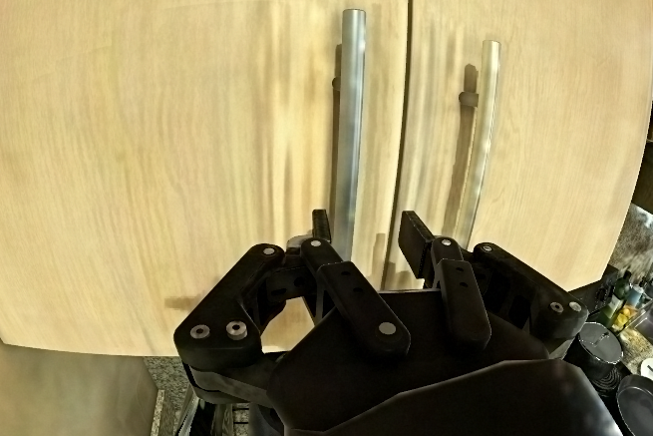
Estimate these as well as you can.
(1) What's the sideways correction so the jaws line up with the spot at pixel (493, 137) (centimetres)? No need to be exact. Write numbers in words.
Solution: right eleven centimetres
(2) where's the spot at pixel (472, 129) from the tool tip, lateral vertical and depth
(Unit: centimetres) No need to be exact. Write numbers in words.
Solution: right nine centimetres, then up five centimetres, then forward five centimetres
(3) If we only count the gripper's forward direction, how far is the spot at pixel (493, 137) from the fingertips (centimetres)? No need to be exact. Write numbers in words.
Solution: six centimetres
